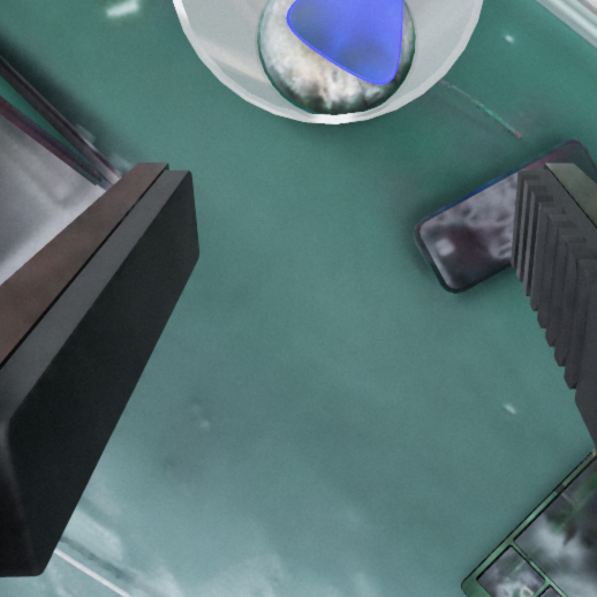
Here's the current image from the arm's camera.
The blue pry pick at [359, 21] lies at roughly two hundred twenty-nine millimetres from the camera.
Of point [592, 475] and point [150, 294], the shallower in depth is point [150, 294].
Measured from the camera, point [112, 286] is sixty-five millimetres away.
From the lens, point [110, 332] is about sixty-five millimetres away.
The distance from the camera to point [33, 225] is two hundred forty-two millimetres.
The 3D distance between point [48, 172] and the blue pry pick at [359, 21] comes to one hundred three millimetres.
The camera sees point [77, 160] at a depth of two hundred twenty-two millimetres.
